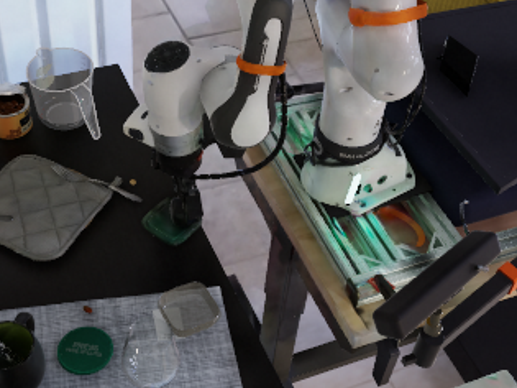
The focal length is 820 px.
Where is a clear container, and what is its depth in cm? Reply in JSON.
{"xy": [184, 306], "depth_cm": 138.6}
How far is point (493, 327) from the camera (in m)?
2.087
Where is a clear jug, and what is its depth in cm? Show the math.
Location: (74, 106)
Edges: (57, 47), (65, 129)
Apparent size = sqrt((65 - 57)^2 + (129 - 47)^2) = 82 px
Physical size ≈ 16.5 cm
Depth = focal length * physical size / apparent size = 820 * 16.5 / 82 = 165.0 cm
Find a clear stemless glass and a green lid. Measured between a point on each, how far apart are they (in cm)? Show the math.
Clear stemless glass: at (148, 336), depth ≈ 129.7 cm
Green lid: at (74, 352), depth ≈ 130.3 cm
Difference across the image ≈ 12.2 cm
Depth difference = 130.3 - 129.7 = 0.6 cm
Straight-line distance = sqrt(difference across the image^2 + depth difference^2) = sqrt(12.2^2 + 0.6^2) = 12.2 cm
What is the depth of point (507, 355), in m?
2.034
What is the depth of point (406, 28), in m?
1.239
